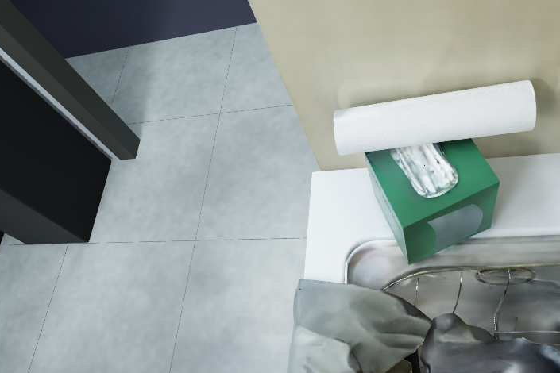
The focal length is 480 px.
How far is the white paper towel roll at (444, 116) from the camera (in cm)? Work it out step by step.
True size ≈ 21.4 cm
Opposite edges: (334, 132), (536, 104)
Apparent size = sqrt((536 - 334)^2 + (132 - 104)^2) = 204 px
Depth = focal length * true size / apparent size = 480 * 21.4 / 204 = 50.4 cm
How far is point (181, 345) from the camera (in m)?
1.656
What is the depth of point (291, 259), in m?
1.666
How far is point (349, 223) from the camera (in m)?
0.703
